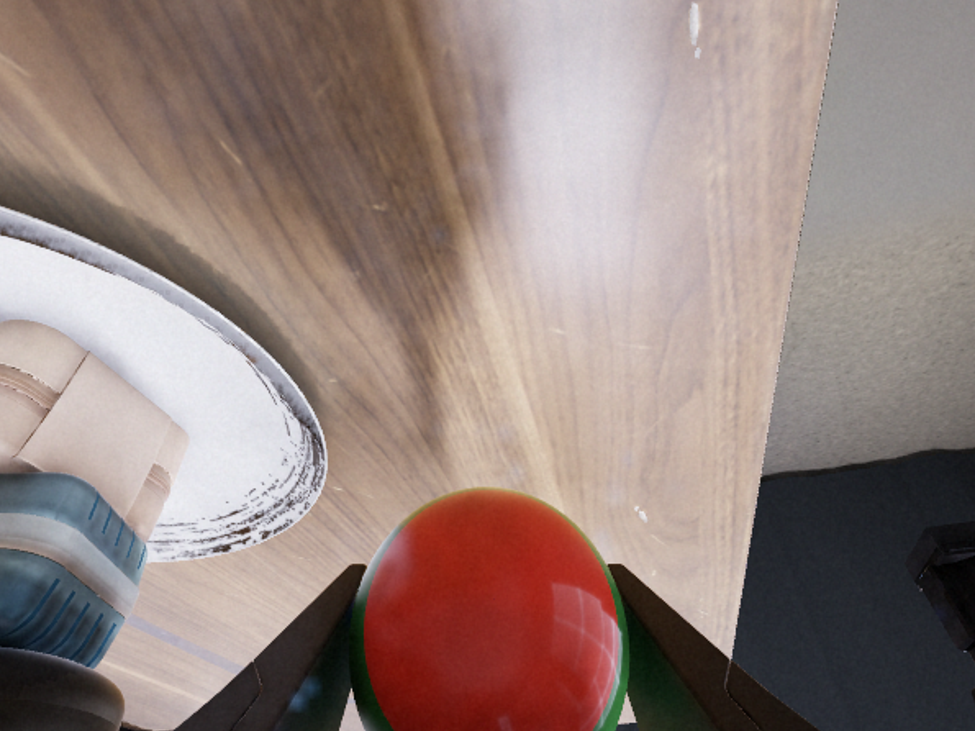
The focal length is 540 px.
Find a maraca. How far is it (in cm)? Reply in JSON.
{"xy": [544, 638], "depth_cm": 8.8}
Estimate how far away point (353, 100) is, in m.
0.155
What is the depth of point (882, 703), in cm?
145.0
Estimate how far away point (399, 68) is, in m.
0.149
